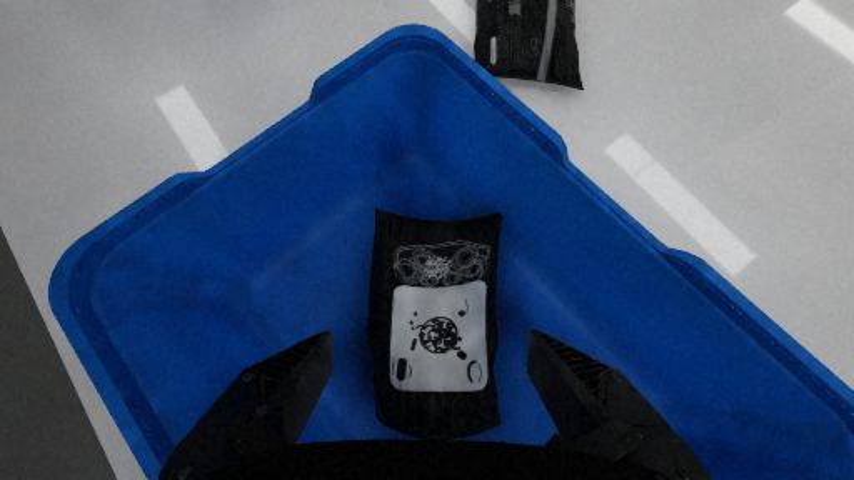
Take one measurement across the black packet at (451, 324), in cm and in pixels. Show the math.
Real span ≈ 8.1 cm
Edge pixels: (366, 324), (498, 324)
Span in pixels = 498 − 366 = 132 px
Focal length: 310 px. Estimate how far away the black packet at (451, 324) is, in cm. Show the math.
Distance from the camera = focal length × real span / span in pixels = 310 × 8.1 / 132 = 19.0 cm
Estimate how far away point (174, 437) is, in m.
0.131
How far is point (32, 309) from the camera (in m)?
0.920
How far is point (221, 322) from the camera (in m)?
0.189
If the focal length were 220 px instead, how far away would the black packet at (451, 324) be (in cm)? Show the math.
Distance from the camera = focal length × real span / span in pixels = 220 × 8.1 / 132 = 13.5 cm
